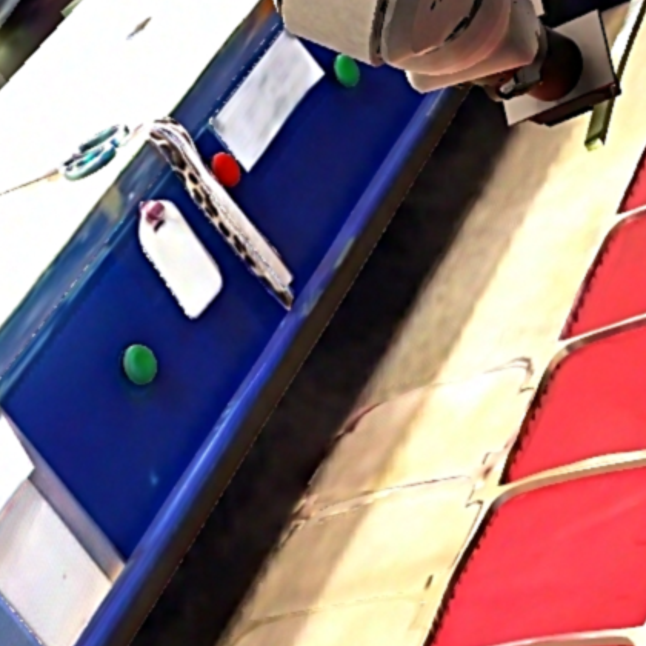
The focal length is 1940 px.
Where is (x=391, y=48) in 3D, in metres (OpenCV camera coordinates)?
(0.038, -0.151, 1.069)

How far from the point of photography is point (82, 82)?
2140 mm

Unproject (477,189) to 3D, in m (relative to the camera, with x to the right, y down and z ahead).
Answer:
(0.177, -0.152, 2.215)

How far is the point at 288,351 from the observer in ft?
6.085

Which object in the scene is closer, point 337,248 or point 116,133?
point 116,133

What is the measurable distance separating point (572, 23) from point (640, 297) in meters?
0.314

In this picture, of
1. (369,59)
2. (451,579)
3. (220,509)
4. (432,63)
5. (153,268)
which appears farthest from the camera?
(220,509)

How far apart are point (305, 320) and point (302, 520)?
0.197 m

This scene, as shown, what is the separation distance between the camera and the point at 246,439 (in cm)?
178.2

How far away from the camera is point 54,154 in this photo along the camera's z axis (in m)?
1.956

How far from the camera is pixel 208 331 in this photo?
1.821 metres

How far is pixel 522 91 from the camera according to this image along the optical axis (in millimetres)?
1544

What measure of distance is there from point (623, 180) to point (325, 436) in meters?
0.410

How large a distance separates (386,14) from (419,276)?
1.079 meters

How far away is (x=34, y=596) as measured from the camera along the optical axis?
159.0 centimetres

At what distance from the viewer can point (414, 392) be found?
1.900 m

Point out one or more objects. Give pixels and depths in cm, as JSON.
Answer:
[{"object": "long olive-green strip", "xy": [622, 43], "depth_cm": 175.3}, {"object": "white paper notice", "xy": [249, 131], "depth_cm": 192.5}, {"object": "beige slab", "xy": [489, 246], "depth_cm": 207.0}]

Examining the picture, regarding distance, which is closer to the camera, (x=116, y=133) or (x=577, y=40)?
(x=577, y=40)
